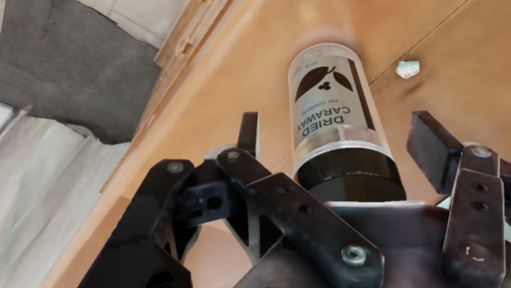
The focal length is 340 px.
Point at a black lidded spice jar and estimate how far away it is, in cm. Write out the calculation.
Location: (333, 72)
Edges: (290, 114), (373, 99)
Size in pixels = sqrt((373 - 290)**2 + (114 - 99)**2) = 84 px
True size ~ 4.0 cm
Distance = focal length * true size / size in pixels = 340 * 4.0 / 84 = 16.2 cm
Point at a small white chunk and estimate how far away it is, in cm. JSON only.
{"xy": [402, 70], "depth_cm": 19.2}
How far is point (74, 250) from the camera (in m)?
0.343
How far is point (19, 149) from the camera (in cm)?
123.5
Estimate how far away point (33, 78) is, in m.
1.247
